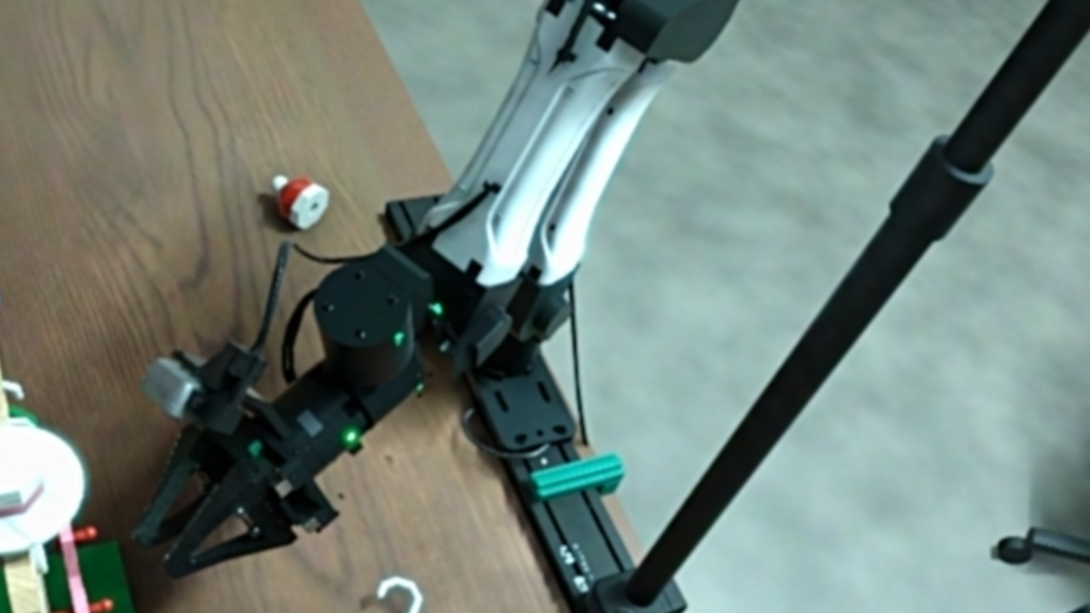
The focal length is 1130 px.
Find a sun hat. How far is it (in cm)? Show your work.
Location: (37, 486)
Edges: (0, 425), (0, 554)
Size in pixels = 554 − 425 = 129 px
Real size ≈ 6.2 cm
Distance from the camera = focal length × real size / size in pixels = 1130 × 6.2 / 129 = 54.3 cm
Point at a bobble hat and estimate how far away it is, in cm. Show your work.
Location: (310, 204)
Edges: (272, 182), (319, 213)
Size in pixels = √((319 − 272)² + (213 − 182)²) = 56 px
Real size ≈ 5.1 cm
Distance from the camera = focal length × real size / size in pixels = 1130 × 5.1 / 56 = 102.9 cm
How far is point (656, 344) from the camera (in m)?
2.095
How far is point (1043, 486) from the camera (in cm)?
212.4
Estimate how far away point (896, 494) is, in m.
2.023
